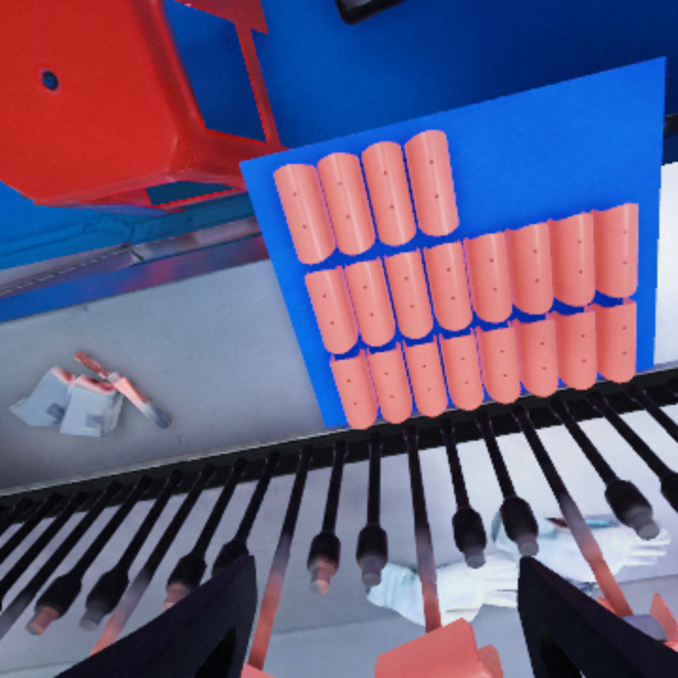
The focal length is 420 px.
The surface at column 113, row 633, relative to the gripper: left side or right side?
left

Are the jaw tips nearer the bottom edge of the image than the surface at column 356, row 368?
yes

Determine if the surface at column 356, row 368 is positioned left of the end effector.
yes

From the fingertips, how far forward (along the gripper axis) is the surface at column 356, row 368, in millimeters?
284 mm

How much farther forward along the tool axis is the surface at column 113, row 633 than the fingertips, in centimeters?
17.0 cm

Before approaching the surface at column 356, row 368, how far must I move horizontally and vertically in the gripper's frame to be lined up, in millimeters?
26 mm left and 31 mm down

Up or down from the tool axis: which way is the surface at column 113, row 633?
down

